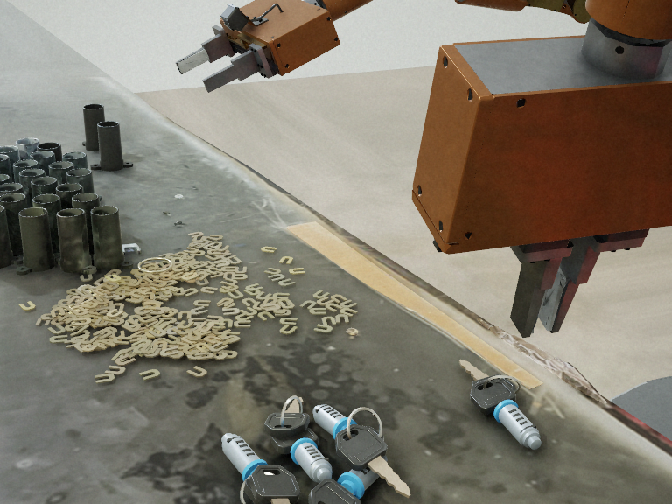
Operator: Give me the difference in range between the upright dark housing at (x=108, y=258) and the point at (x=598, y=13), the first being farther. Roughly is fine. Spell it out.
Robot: thirty-six centimetres
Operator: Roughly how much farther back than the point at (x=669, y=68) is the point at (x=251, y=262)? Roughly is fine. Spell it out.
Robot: thirty-five centimetres
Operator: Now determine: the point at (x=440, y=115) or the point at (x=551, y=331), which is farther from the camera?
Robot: the point at (x=551, y=331)
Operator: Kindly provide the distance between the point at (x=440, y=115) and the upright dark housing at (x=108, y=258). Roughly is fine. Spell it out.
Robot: forty centimetres
